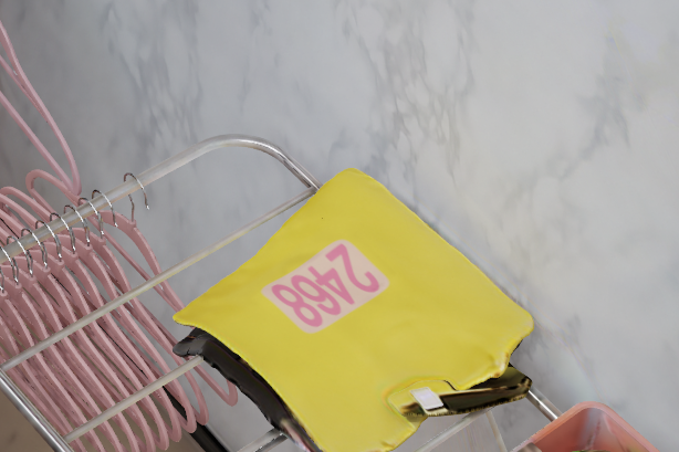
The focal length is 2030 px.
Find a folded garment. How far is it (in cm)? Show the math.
Pixel: (486, 397)
Edge pixels: (392, 405), (532, 383)
Size in the image = √((532 - 392)² + (405 - 383)²) = 142 px
Actual size ≈ 15.6 cm
Distance from the camera = focal length × actual size / size in the image = 2030 × 15.6 / 142 = 223.0 cm
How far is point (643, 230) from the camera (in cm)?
204.3
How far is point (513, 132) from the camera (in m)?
2.142
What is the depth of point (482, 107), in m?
2.166
